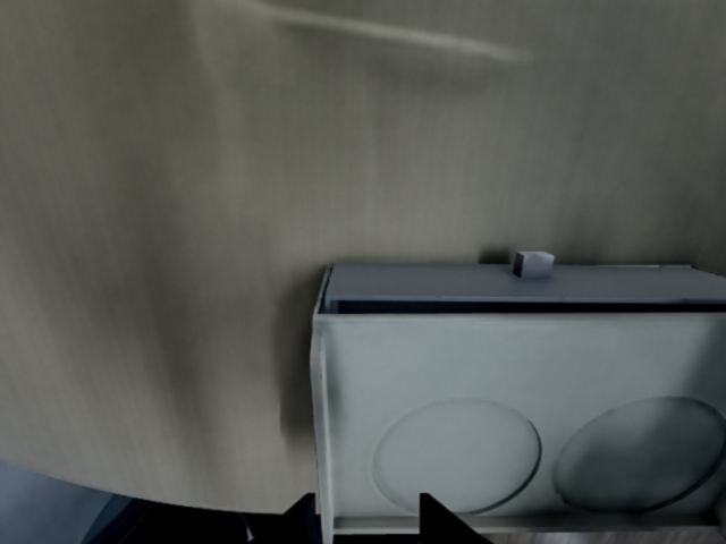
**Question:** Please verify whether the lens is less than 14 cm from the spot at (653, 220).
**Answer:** no

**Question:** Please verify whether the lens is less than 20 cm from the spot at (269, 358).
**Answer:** no

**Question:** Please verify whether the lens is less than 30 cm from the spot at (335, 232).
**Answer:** yes

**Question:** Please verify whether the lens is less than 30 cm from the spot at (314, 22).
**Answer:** yes

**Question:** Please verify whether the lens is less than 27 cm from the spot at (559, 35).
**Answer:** yes

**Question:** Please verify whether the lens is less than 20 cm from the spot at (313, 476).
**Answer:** no

